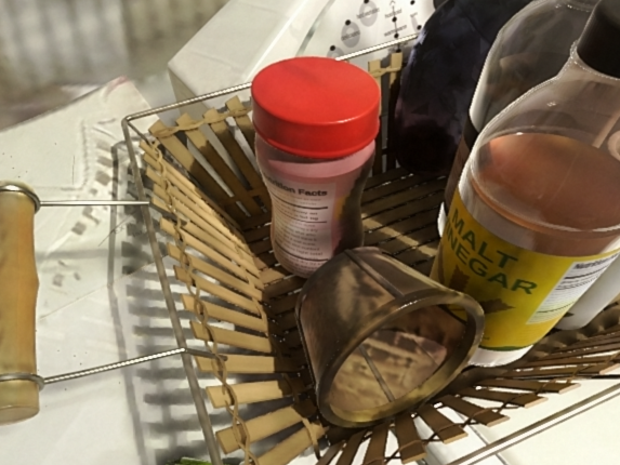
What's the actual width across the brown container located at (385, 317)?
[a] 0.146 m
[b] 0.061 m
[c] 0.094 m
[c] 0.094 m
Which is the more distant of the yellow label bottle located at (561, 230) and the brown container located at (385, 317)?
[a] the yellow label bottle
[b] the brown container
[b] the brown container
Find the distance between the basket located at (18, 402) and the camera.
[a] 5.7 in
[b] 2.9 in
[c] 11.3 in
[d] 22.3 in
[a] 5.7 in
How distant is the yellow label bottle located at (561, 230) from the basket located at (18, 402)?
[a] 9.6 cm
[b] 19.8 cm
[b] 19.8 cm
